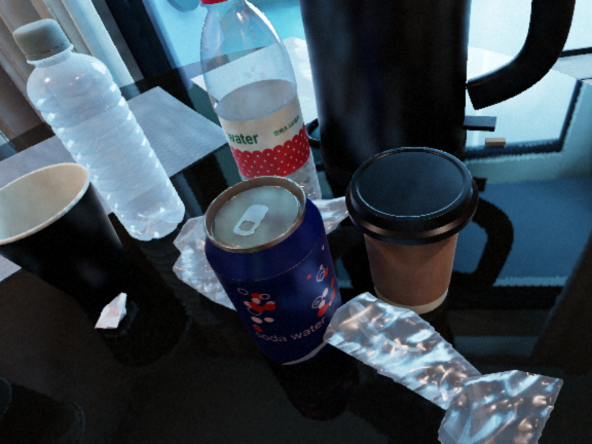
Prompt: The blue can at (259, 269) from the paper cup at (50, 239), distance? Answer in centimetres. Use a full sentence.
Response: Going straight from the blue can at (259, 269) to the paper cup at (50, 239) covers 18.1 cm.

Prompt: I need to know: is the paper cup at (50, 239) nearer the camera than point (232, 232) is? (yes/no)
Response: No

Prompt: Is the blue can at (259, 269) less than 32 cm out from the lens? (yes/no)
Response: Yes

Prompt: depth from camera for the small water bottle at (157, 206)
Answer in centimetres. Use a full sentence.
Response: The small water bottle at (157, 206) lies at roughly 35.3 cm from the camera.

